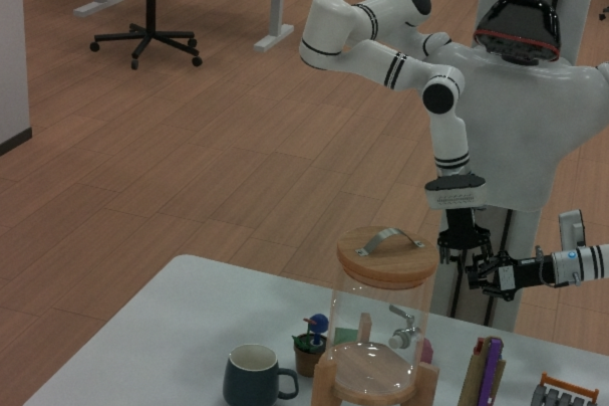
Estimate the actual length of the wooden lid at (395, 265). 0.15 metres
